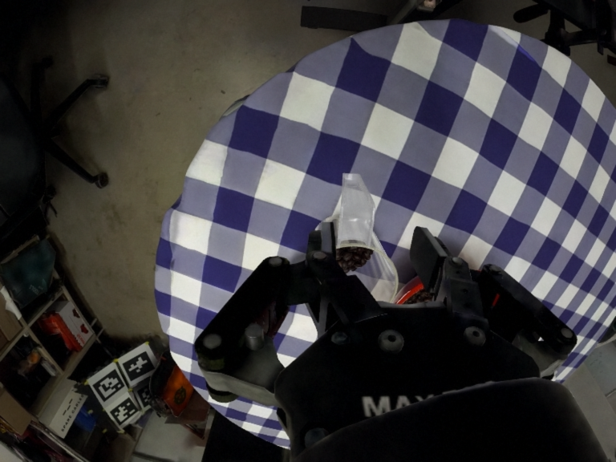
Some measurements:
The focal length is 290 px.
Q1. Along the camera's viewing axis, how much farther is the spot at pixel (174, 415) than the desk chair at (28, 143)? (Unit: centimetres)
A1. 62.7

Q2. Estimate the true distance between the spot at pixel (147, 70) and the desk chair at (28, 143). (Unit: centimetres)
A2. 51.3

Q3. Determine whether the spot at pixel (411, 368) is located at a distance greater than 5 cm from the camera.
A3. yep

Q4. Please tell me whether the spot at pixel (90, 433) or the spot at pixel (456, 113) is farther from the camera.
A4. spot at pixel (90, 433)

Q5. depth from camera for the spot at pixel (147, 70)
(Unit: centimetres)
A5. 86.4

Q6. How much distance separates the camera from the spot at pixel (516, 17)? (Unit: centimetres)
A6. 29.0

